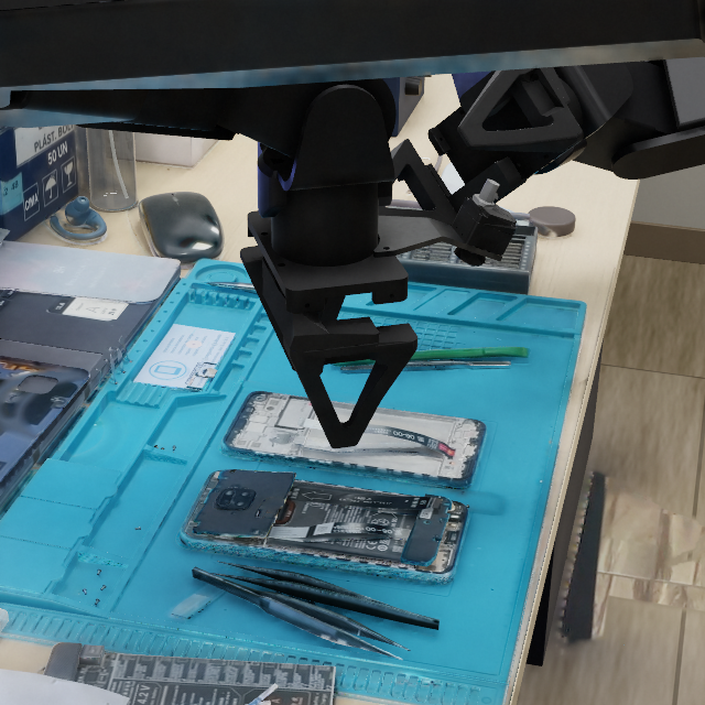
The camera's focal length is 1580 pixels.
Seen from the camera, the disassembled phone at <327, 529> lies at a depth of 90.9 cm.
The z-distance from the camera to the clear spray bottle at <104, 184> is 131.5 cm.
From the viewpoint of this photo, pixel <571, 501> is 210.9 cm away.
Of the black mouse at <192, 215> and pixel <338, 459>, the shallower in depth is pixel <338, 459>.
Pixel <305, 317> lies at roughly 80.3 cm from the camera.
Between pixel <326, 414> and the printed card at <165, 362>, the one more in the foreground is pixel <326, 414>.
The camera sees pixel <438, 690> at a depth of 81.2 cm.
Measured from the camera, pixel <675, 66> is 109.9 cm away.
